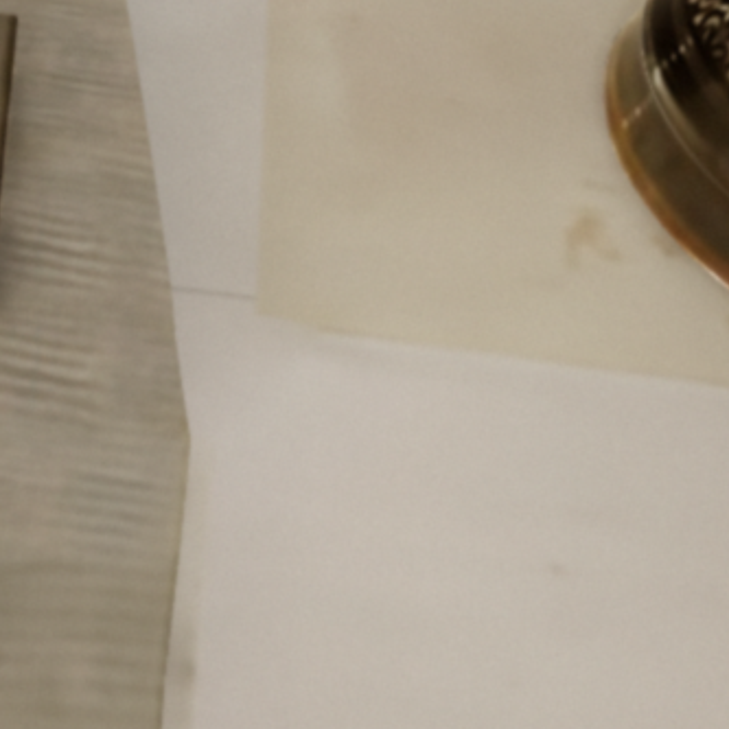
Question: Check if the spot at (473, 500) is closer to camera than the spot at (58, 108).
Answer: yes

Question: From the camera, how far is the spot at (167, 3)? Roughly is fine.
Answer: It's 59 cm away.

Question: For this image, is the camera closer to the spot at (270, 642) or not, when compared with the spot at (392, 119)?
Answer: yes

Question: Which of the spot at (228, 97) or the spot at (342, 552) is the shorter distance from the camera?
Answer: the spot at (342, 552)

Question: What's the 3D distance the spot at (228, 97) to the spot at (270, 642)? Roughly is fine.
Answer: I get 21 cm.

